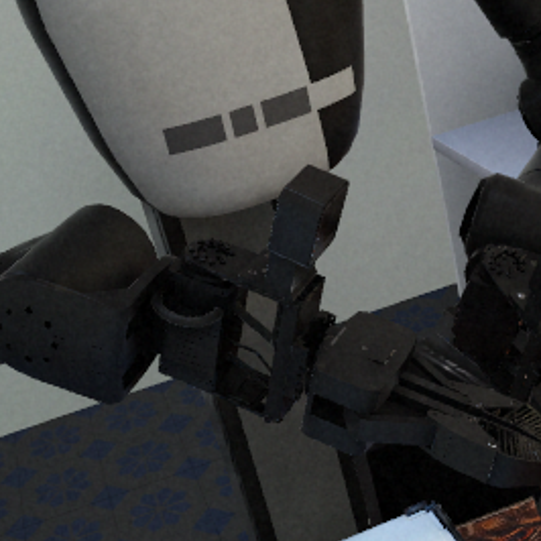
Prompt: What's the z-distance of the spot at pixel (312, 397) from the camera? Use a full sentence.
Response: From where the picture was taken, the spot at pixel (312, 397) is about 72.4cm away.

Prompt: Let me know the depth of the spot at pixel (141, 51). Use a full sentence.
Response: Measured from the camera, the spot at pixel (141, 51) is 98.2cm away.

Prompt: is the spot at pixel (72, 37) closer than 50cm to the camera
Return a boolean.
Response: False

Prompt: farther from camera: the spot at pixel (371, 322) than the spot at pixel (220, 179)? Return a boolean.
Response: False

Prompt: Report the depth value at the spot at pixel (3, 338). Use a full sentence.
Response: The distance from the camera to the spot at pixel (3, 338) is 75.5cm.

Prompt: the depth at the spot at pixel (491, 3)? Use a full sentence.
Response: The distance between the lens and the spot at pixel (491, 3) is 112.7cm.

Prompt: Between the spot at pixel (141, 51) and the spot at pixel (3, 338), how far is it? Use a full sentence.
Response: distance from the spot at pixel (3, 338) to the spot at pixel (141, 51) is roughly 32.3cm

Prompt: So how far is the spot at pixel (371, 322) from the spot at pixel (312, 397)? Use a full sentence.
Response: The actual distance between the spot at pixel (371, 322) and the spot at pixel (312, 397) is close to 7.2cm.

